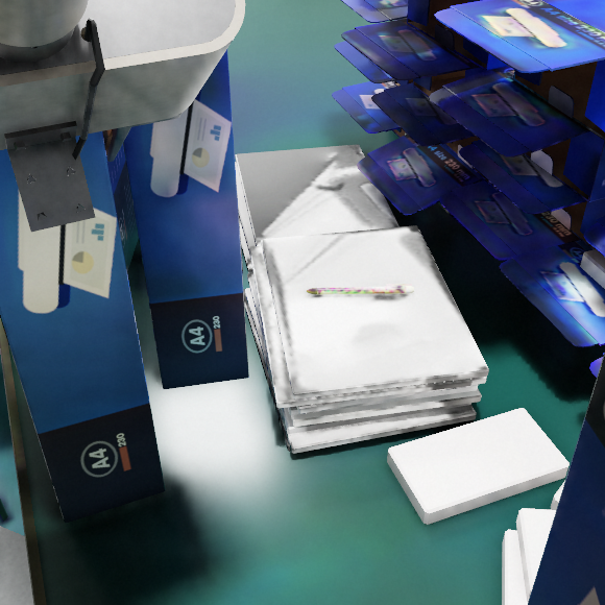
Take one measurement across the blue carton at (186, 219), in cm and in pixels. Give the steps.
Real size: about 7.2 cm
Endpoints: (135, 223), (238, 216)
Apparent size = sqrt((238 - 135)^2 + (223 - 216)^2) = 103 px
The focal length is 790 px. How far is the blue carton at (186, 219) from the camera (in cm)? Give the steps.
Depth = focal length * real size / apparent size = 790 * 7.2 / 103 = 55.2 cm
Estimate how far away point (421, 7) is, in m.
0.707
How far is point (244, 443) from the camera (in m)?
0.607
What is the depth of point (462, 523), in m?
0.554
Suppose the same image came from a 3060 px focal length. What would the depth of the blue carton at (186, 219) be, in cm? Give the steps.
Depth = focal length * real size / apparent size = 3060 * 7.2 / 103 = 213.9 cm
